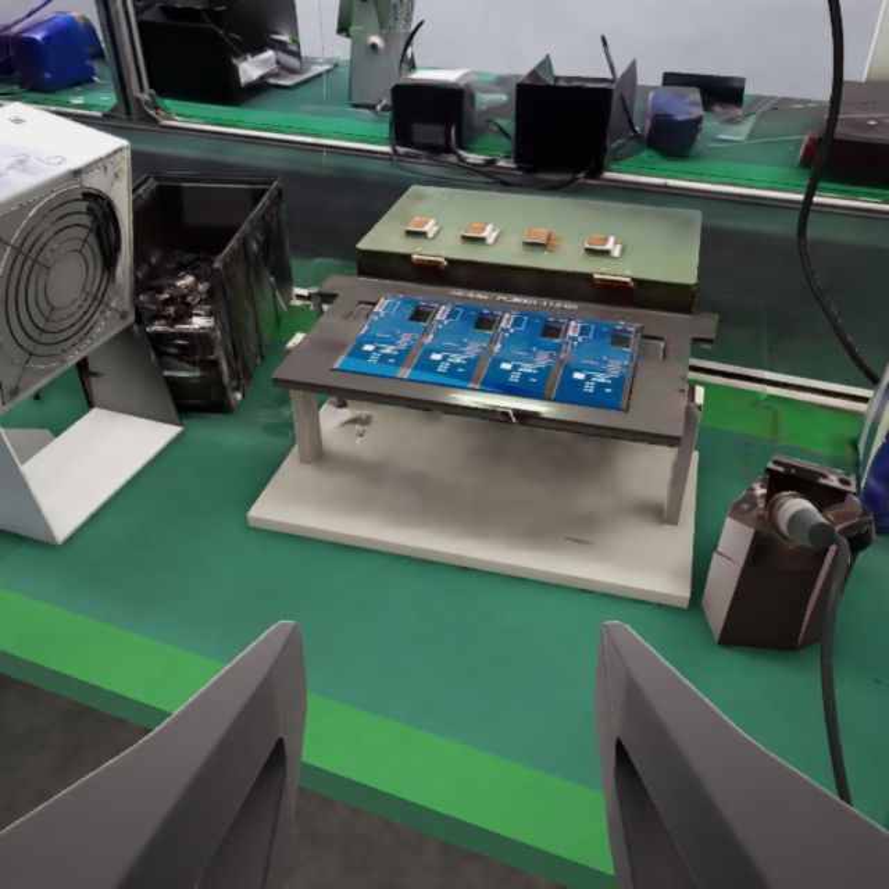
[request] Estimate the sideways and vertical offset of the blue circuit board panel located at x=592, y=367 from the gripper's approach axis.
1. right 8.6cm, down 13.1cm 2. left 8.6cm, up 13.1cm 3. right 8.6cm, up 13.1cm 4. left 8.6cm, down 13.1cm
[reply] 1. right 8.6cm, down 13.1cm
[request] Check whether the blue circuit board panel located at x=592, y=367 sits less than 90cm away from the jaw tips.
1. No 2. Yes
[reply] 2. Yes
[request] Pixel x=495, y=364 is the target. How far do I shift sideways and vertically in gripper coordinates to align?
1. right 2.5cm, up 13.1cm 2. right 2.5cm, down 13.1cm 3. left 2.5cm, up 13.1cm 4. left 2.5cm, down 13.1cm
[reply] 2. right 2.5cm, down 13.1cm
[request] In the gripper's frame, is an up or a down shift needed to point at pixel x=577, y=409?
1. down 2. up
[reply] 1. down
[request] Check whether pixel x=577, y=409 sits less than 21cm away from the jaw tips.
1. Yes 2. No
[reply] 2. No
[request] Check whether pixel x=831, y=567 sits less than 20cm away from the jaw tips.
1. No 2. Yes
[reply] 1. No
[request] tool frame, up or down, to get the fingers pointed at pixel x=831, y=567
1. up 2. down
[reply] 2. down
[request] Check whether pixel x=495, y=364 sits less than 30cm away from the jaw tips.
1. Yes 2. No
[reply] 2. No
